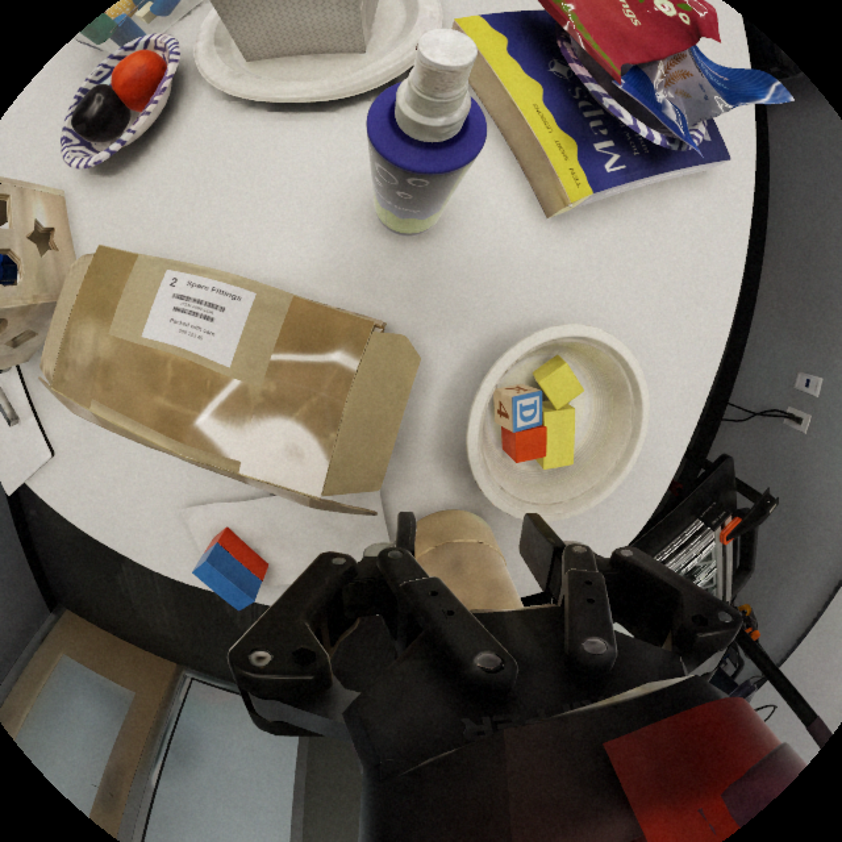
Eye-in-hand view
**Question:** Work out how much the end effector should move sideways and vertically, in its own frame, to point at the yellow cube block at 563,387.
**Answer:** Go 9.0 centimetres right and 6.0 centimetres up.

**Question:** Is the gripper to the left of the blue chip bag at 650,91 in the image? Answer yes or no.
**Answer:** Yes

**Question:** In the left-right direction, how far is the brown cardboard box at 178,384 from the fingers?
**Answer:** Probably 17.9 centimetres left.

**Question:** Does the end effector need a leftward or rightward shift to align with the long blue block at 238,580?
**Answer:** Hmm, left.

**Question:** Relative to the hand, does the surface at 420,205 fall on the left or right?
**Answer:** It's left for the surface at 420,205.

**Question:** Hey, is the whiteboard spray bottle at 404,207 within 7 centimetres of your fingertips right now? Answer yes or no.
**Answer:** No

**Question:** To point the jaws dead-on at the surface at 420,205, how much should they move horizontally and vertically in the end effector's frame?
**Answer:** It's 2.2 centimetres left and 16.3 centimetres up.

